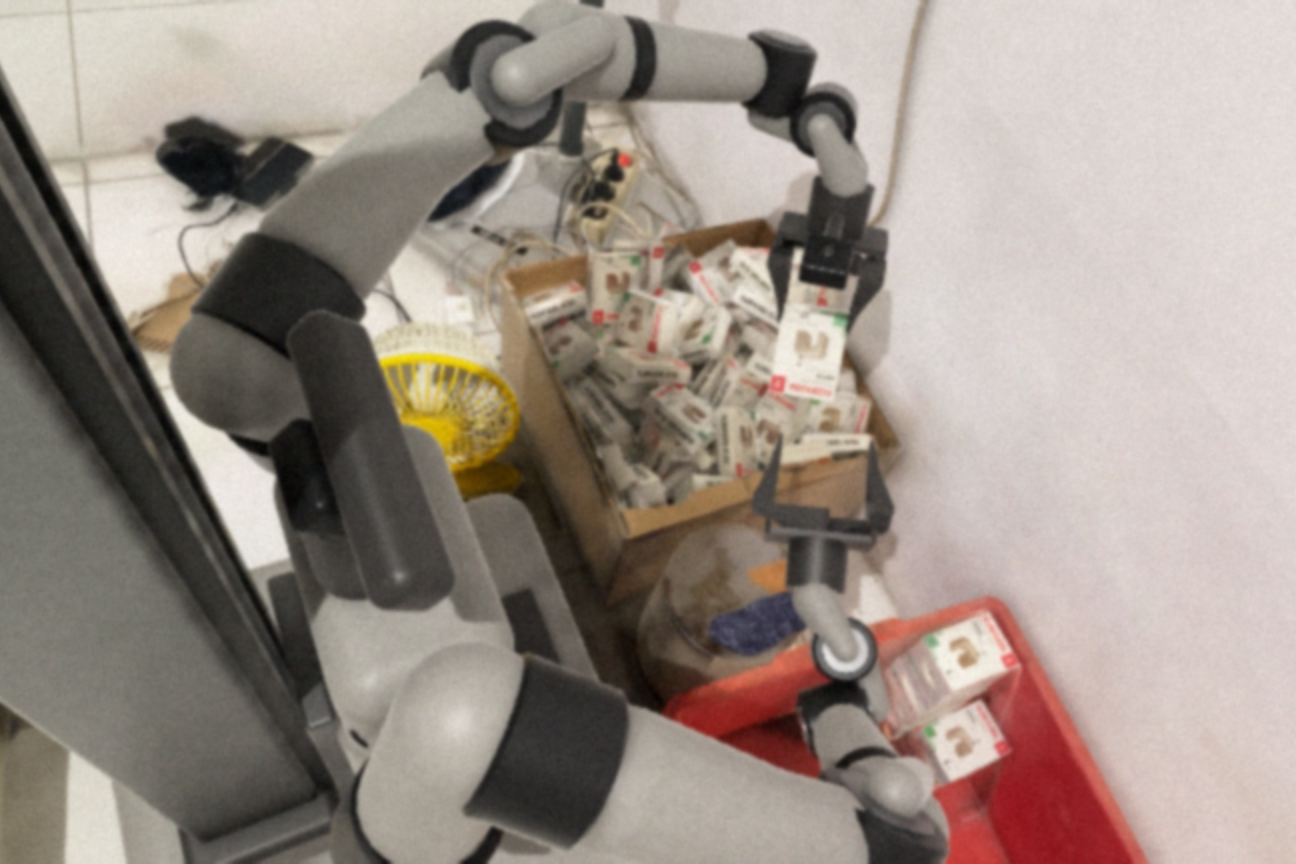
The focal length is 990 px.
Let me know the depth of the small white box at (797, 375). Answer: 0.99m from the camera.
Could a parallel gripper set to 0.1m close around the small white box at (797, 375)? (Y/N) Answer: Y
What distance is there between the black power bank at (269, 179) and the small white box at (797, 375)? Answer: Looks like 1.00m.
